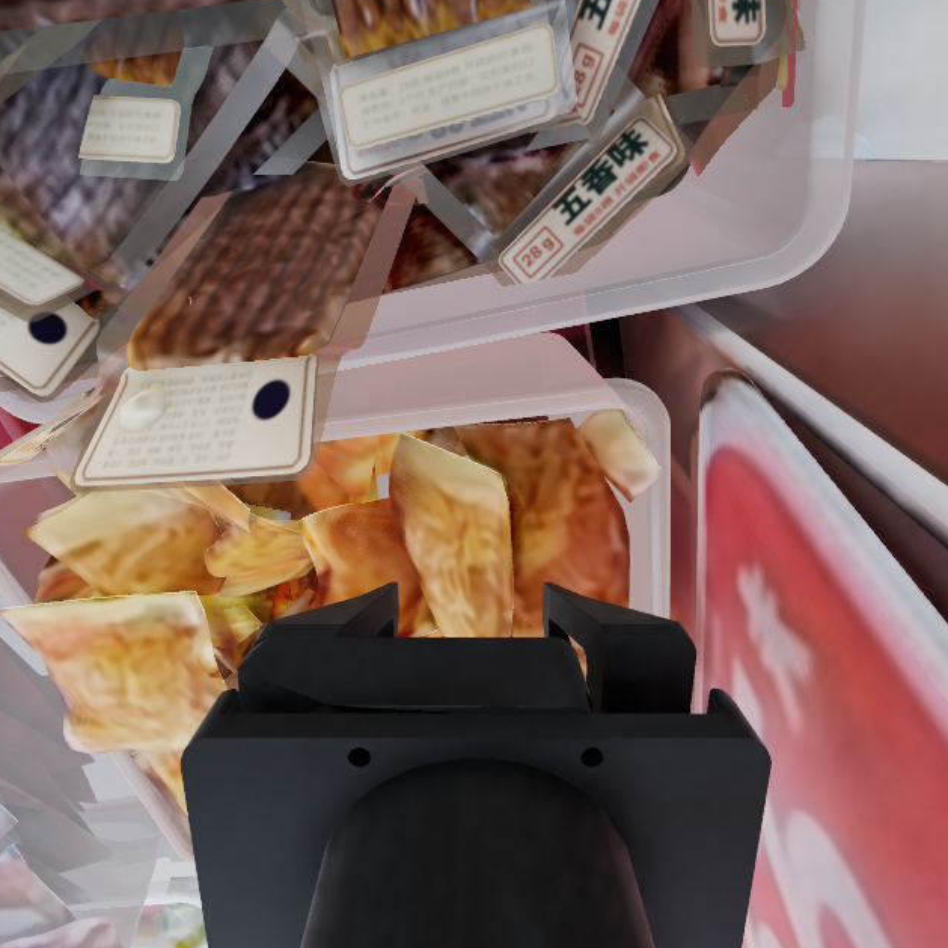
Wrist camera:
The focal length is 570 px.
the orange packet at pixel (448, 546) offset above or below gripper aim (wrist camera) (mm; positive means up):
+6
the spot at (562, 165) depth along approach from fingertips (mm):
20
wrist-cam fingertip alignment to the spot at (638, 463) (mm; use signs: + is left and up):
[-64, +42]
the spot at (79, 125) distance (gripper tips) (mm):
197
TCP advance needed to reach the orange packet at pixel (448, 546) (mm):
30
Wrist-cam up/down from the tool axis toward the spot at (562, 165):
up
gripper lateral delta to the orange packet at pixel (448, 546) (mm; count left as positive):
+9
